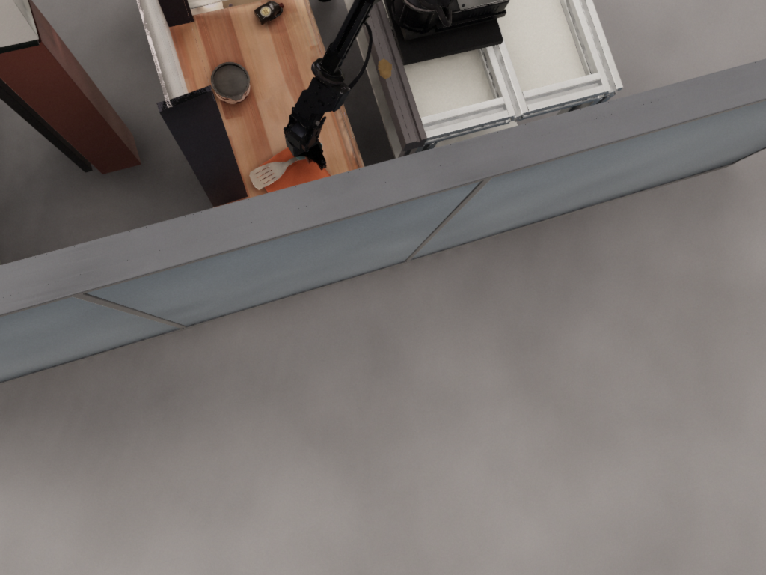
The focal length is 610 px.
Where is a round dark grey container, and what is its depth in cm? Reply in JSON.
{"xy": [229, 79], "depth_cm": 107.0}
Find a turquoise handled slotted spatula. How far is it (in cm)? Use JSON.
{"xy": [277, 168], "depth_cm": 105.8}
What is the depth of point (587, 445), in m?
1.639
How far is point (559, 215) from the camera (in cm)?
166.9
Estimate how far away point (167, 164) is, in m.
1.591
